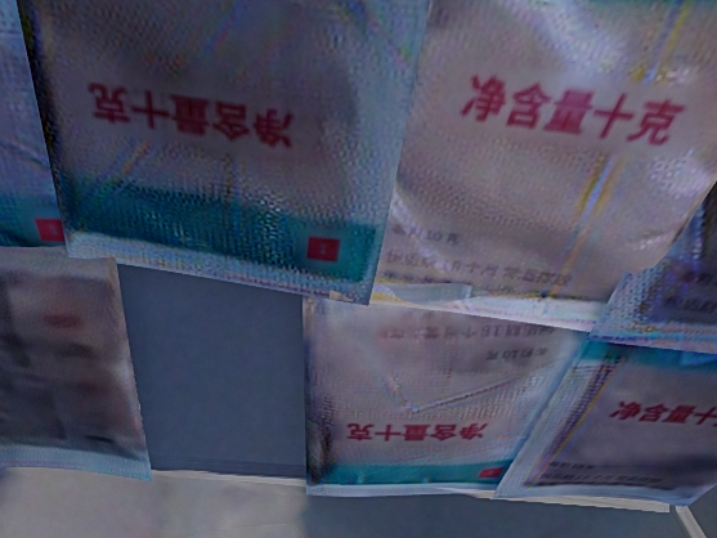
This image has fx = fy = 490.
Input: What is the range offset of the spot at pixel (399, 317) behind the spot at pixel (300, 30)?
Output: 4.2 centimetres
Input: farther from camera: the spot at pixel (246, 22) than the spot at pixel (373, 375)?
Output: no
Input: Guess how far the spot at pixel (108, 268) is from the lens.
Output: 13.2 centimetres
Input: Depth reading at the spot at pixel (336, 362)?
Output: 15.3 centimetres
